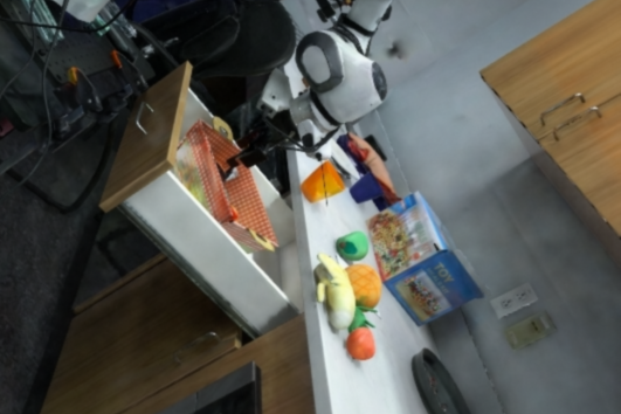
The dark gray pan @ (459,409) from the yellow banana toy @ (329,289), distance? Answer in feet. Answer: Around 2 feet
The toy food set box @ (409,227) from the red toy fruit @ (356,343), distance? Answer in feet. Answer: Around 2 feet
Width of the toy food set box @ (409,227) please. Answer in feet. Answer: Around 1 foot
Which is nearer in depth, the dark gray pan @ (459,409) or the red toy fruit? Answer: The red toy fruit
Can the hand, opened 0.1 feet, get around the yellow banana toy @ (329,289)? Answer: Nope
